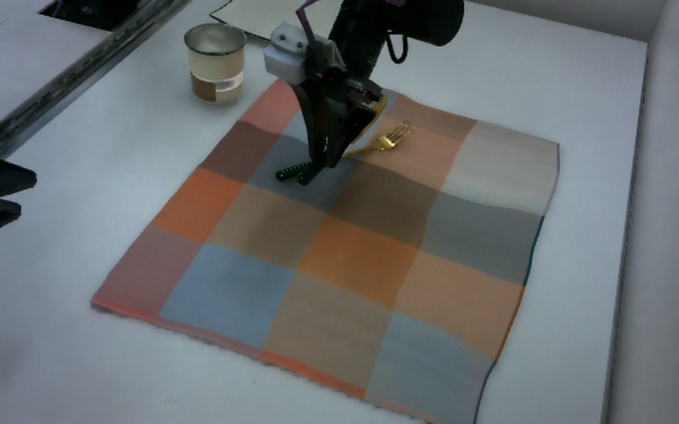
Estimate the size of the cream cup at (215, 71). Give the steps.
Physical size ≈ 10.6 cm
Edge pixels: (215, 22), (215, 103)
Size in pixels = 103 - 22 = 81 px
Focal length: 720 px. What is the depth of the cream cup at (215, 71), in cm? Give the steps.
Distance from the camera = focal length × physical size / size in pixels = 720 × 10.6 / 81 = 94.2 cm
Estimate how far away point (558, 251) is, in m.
0.806
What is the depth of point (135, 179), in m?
0.839
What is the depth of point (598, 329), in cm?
72.8
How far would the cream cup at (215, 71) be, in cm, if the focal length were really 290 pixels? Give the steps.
Distance from the camera = focal length × physical size / size in pixels = 290 × 10.6 / 81 = 38.0 cm
